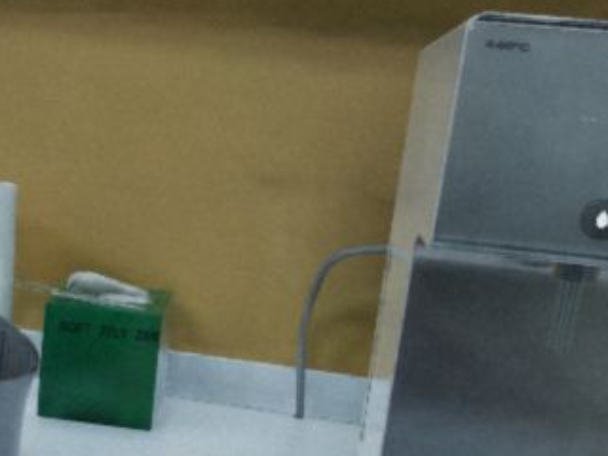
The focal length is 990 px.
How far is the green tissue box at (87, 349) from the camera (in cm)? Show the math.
True size ≈ 12.5 cm
Edge pixels: (81, 421), (92, 294)
Apparent size = √((92 - 81)² + (421 - 294)²) = 127 px
Distance = focal length · true size / apparent size = 990 · 12.5 / 127 = 97.4 cm
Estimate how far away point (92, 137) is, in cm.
105.6
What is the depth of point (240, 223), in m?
1.051
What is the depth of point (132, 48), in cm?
102.7
